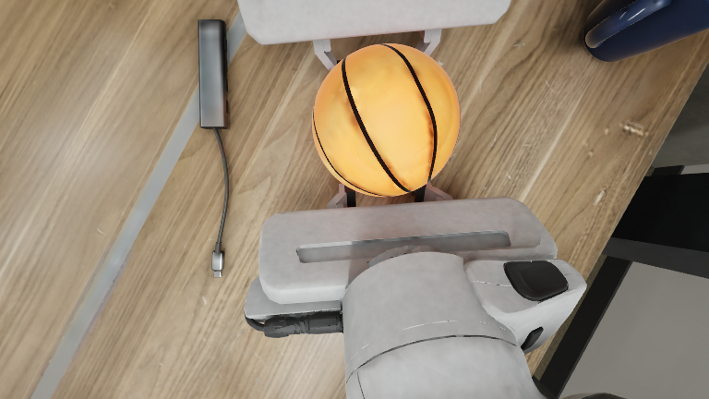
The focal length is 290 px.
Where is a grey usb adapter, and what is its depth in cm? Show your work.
Location: (212, 47)
Opposite edges: (212, 19), (214, 127)
Apparent size = √((214 - 212)² + (127 - 19)²) = 108 px
Real size ≈ 11.1 cm
Distance from the camera = focal length · real size / apparent size = 290 · 11.1 / 108 = 29.8 cm
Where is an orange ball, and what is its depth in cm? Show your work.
Location: (392, 150)
Opposite edges: (386, 43), (386, 196)
Apparent size = 196 - 43 = 153 px
Real size ≈ 10.8 cm
Distance from the camera = focal length · real size / apparent size = 290 · 10.8 / 153 = 20.5 cm
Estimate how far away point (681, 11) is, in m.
0.231
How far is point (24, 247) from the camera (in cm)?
30.9
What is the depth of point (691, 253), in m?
0.462
